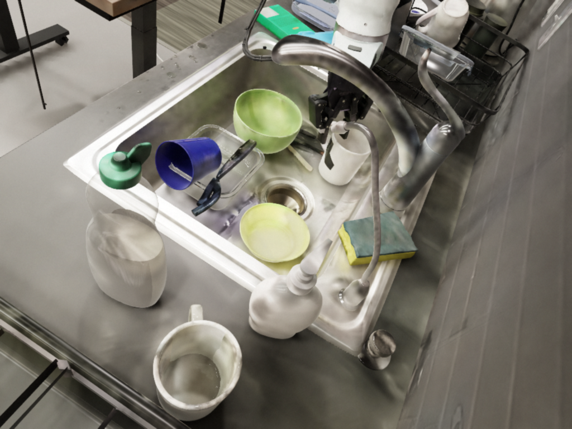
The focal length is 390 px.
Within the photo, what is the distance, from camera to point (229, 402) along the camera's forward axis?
1.424ft

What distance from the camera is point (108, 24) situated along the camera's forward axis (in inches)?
84.74

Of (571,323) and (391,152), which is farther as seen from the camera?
(391,152)

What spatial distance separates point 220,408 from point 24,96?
1809 mm

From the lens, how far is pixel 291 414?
0.445 meters

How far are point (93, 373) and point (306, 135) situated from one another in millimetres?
699

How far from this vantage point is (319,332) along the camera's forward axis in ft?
1.666

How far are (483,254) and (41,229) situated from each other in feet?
1.864

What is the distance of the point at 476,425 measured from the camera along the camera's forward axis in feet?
1.108

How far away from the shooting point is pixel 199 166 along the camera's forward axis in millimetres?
640

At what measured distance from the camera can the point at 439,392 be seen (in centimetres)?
42.4

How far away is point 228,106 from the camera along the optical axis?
34.88 inches

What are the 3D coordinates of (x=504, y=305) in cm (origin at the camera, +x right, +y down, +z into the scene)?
(22.5, 9.4, 40.4)

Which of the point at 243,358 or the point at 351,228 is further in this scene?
the point at 351,228

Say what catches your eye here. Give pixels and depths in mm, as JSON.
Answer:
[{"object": "white mug", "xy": [198, 356], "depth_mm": 443}, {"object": "clear dish soap bottle", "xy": [124, 242], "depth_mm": 354}, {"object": "tap spout", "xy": [329, 58], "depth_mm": 526}, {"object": "blue container", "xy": [206, 158], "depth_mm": 659}, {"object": "white hand soap bottle", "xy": [278, 318], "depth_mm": 431}, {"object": "black dish rack", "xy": [468, 105], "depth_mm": 932}]

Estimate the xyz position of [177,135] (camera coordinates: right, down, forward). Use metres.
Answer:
(-0.208, -0.152, 0.759)

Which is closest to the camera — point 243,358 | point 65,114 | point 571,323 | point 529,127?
point 571,323

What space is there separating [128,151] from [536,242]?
57.7 centimetres
